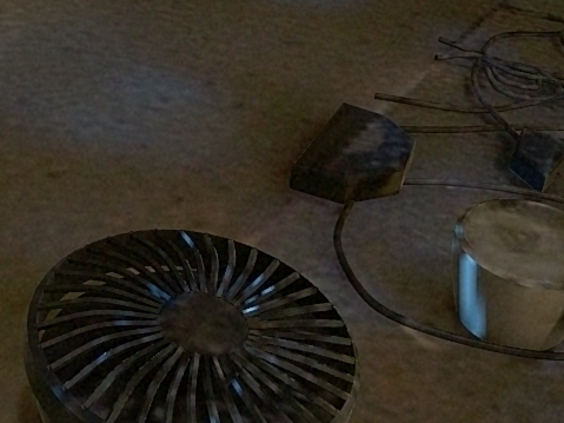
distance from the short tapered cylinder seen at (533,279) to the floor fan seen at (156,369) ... 289 mm
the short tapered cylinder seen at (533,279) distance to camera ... 860 mm
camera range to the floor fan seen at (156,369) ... 739 mm
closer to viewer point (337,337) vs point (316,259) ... point (337,337)
